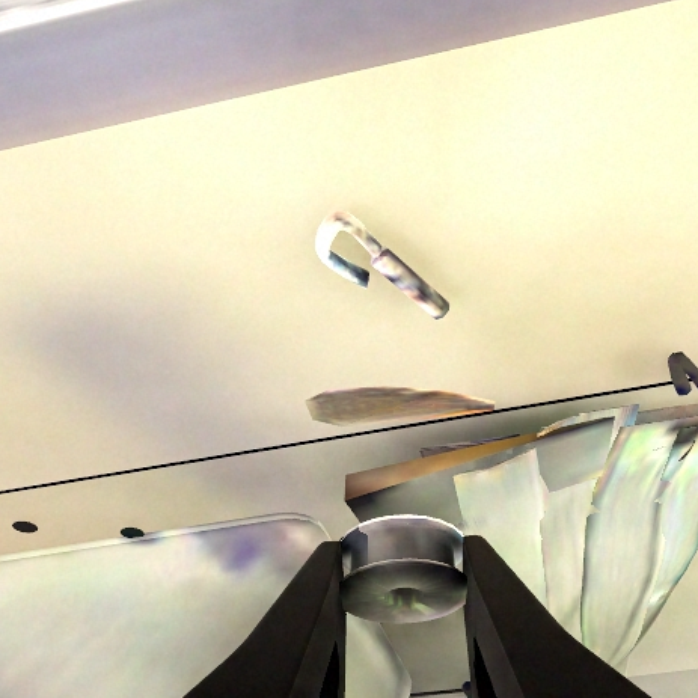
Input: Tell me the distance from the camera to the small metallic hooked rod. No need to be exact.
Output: roughly 10 cm
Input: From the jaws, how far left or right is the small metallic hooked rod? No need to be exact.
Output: left 1 cm
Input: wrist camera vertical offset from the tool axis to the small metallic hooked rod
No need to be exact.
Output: up 5 cm
